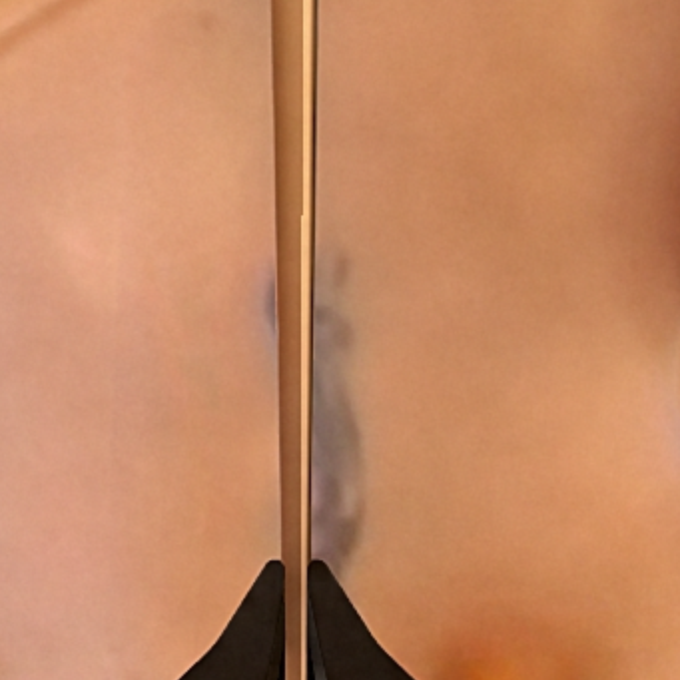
what depth is the surface at [282, 242] at
Tell me briefly. Roughly 8.1 cm from the viewpoint.
How far does the camera sit from the wooden chopstick seen at [288, 28]? Tell me briefly. About 7.3 cm from the camera.
I need to know which of the surface at [286, 397] and the surface at [345, 677] is farther from the camera. Tell me briefly. The surface at [286, 397], by depth.
